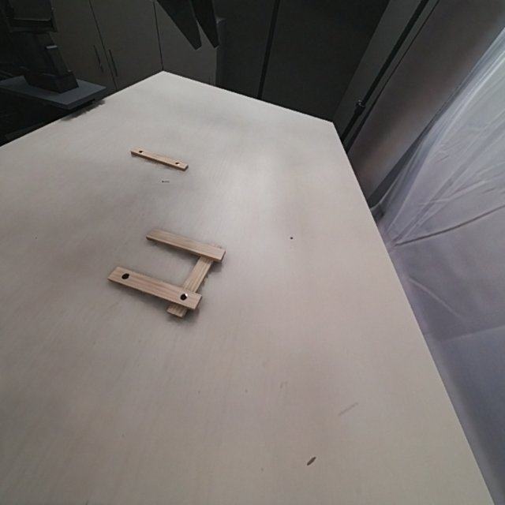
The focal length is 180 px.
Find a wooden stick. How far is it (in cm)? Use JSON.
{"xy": [170, 161], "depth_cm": 35.9}
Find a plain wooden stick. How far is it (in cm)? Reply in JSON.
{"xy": [158, 235], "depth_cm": 25.3}
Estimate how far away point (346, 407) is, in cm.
18.8
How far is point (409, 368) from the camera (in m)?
0.226
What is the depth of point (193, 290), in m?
0.218
